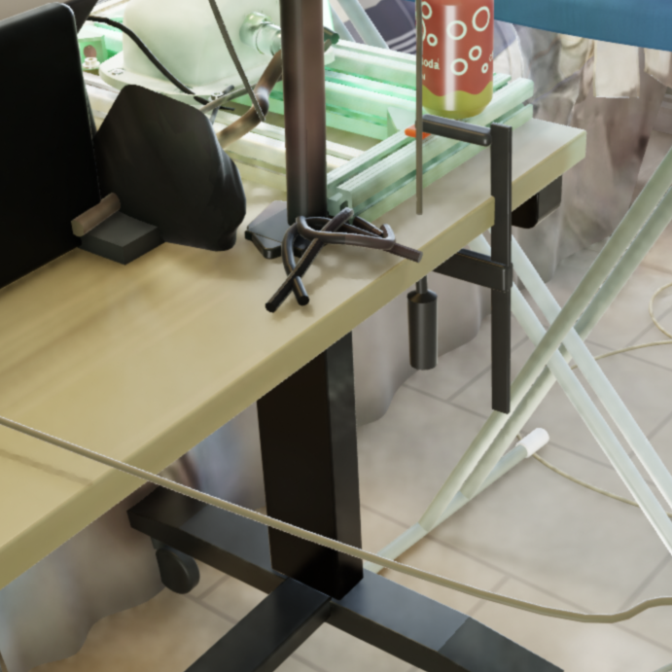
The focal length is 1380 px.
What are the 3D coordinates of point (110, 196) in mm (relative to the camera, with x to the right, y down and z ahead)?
(-177, -109, 1086)

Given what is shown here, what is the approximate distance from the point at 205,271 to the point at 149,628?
0.954m

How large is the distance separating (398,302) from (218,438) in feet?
1.516

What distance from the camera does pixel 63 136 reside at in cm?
102.6

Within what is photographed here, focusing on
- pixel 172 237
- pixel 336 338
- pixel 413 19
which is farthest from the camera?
pixel 413 19

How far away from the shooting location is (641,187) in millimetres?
2949

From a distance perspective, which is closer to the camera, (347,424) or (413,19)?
(347,424)

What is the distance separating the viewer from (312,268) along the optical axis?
1033 mm

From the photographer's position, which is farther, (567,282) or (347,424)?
(567,282)

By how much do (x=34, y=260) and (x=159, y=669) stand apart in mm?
908

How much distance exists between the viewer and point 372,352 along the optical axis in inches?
86.91

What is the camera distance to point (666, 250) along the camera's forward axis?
2.704m

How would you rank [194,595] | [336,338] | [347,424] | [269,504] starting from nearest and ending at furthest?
[336,338], [347,424], [269,504], [194,595]

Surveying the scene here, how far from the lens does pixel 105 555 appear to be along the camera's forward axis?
1850mm

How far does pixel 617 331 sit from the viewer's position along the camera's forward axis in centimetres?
245.8

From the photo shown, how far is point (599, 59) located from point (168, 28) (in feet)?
4.518

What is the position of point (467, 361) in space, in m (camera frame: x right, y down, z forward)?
(0.228, 0.044, 2.397)

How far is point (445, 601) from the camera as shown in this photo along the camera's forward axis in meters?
1.885

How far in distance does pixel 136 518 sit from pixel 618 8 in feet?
3.113

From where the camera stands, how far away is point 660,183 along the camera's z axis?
4.757ft

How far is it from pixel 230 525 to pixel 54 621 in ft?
0.855

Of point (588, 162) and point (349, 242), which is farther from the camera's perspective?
point (588, 162)

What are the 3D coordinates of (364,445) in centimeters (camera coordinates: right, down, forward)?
(4.5, 17.5, 220.0)
